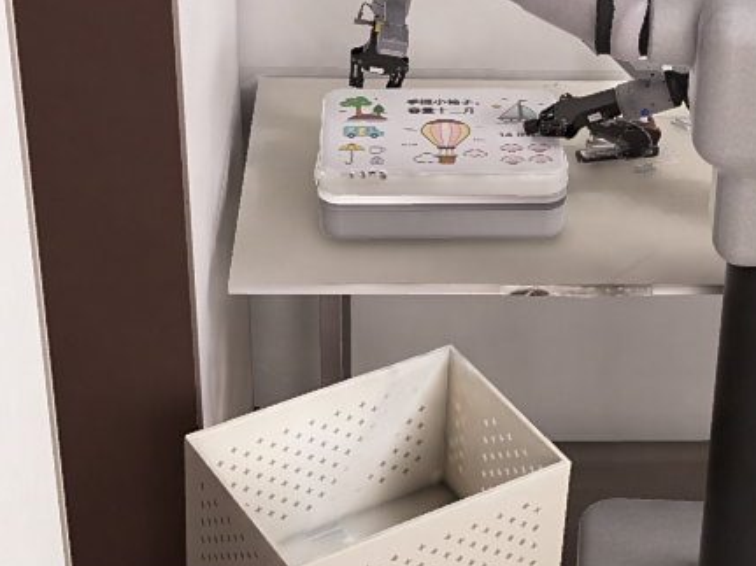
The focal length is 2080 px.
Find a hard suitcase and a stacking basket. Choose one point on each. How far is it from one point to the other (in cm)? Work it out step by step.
Hard suitcase: pixel (439, 167), depth ≈ 296.3 cm
Stacking basket: pixel (292, 496), depth ≈ 281.7 cm
Difference in the image plane ≈ 48.4 cm
Depth difference = 296.3 - 281.7 = 14.6 cm
Straight-line distance = sqrt(difference in the image plane^2 + depth difference^2) = sqrt(48.4^2 + 14.6^2) = 50.6 cm
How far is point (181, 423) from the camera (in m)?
2.856
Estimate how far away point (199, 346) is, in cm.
283.5
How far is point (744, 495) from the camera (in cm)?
292.8
